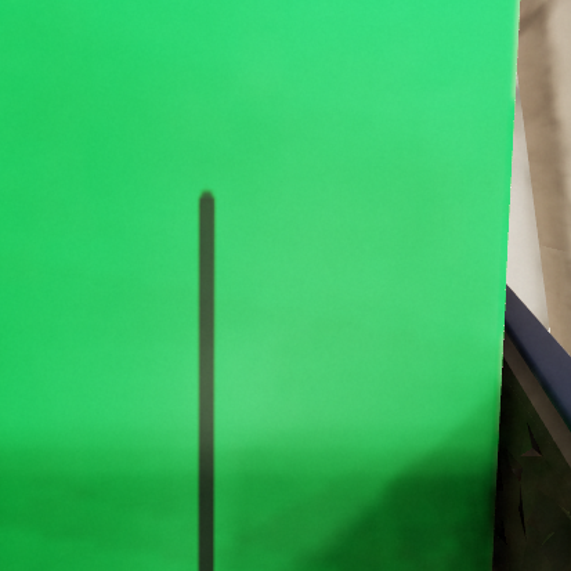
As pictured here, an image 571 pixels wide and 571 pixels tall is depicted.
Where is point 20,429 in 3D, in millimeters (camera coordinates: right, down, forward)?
(-28, 15, 74)

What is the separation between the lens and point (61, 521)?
0.245 ft

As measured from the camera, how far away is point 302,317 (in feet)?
0.24

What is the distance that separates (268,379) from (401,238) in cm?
2.0

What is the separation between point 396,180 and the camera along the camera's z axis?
0.07m

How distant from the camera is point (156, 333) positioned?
7.3 centimetres

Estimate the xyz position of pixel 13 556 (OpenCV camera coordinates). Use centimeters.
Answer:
(-2.9, 2.9, 7.5)

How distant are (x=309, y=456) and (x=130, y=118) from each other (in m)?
0.04

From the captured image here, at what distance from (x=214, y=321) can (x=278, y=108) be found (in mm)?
22

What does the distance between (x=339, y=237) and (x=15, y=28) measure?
3.8 cm

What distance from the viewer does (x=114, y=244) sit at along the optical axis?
0.237 feet

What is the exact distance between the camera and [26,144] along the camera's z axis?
7.1 centimetres

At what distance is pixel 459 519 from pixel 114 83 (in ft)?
0.19

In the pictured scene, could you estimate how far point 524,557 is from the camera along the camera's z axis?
0.224 ft

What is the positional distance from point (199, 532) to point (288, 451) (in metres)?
0.01

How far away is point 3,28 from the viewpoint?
7.0 centimetres

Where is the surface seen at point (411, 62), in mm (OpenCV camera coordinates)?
(12, -22, 71)

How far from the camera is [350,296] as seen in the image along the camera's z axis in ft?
0.24
